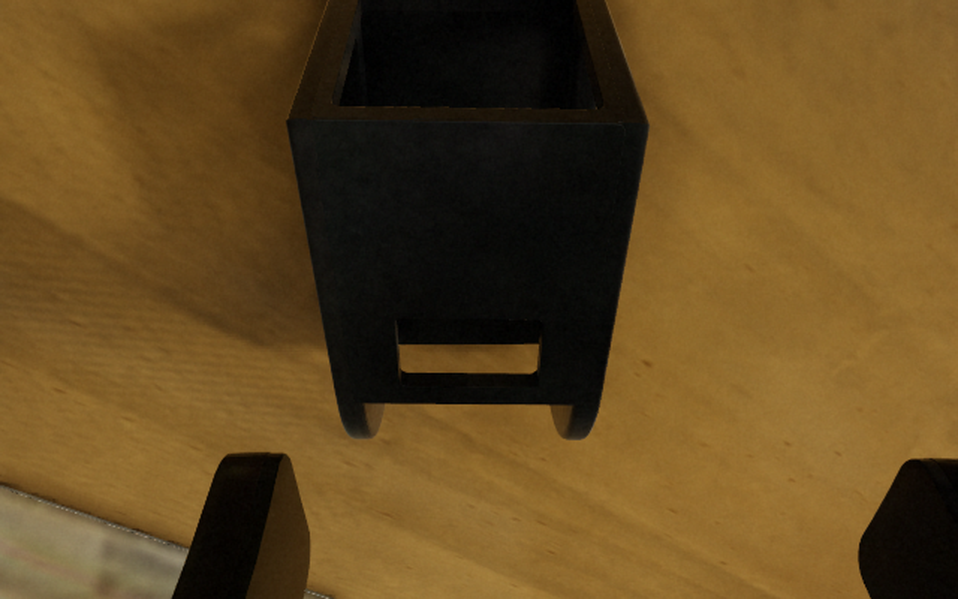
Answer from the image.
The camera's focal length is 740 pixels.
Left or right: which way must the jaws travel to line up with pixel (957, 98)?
right
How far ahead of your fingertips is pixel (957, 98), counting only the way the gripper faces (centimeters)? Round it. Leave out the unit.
7
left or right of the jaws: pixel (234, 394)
left
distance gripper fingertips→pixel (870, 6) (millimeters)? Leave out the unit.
90
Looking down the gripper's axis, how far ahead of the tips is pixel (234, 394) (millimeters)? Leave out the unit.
67
